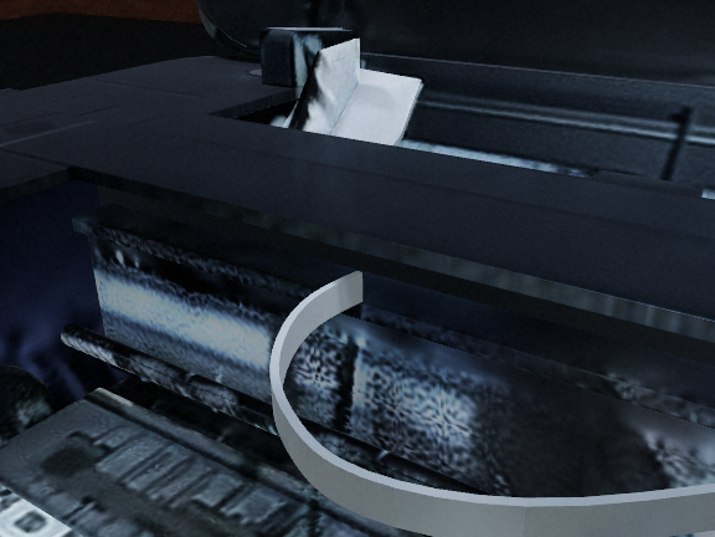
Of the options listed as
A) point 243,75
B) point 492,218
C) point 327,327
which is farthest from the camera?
point 243,75

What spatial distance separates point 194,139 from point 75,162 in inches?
1.33

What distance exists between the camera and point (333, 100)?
0.920 ft

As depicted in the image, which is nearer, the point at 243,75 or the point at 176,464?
the point at 176,464

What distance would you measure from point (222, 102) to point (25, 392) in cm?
11.2

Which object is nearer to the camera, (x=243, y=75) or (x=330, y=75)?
(x=330, y=75)

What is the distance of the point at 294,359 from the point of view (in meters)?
0.192

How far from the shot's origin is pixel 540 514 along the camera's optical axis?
0.100 m

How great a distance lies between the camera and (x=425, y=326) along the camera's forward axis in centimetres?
15.9

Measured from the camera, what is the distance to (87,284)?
24.1cm

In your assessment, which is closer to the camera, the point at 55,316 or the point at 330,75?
the point at 55,316

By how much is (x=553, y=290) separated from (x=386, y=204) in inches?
1.91

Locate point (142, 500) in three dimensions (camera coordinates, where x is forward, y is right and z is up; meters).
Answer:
(0.190, -0.053, -0.057)

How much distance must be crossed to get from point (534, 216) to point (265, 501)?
95mm

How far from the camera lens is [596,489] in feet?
0.507

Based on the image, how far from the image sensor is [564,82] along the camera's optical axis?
25.2 cm

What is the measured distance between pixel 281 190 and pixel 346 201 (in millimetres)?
17

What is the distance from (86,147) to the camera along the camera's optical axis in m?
0.213

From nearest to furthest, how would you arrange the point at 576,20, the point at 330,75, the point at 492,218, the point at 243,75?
the point at 492,218
the point at 576,20
the point at 330,75
the point at 243,75

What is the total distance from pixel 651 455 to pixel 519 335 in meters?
0.033

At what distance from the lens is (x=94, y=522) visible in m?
0.183

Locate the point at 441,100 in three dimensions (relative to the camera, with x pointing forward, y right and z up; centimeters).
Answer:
(27.2, 3.0, 6.0)

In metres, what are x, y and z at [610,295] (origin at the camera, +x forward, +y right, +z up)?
(0.126, 0.042, -0.004)
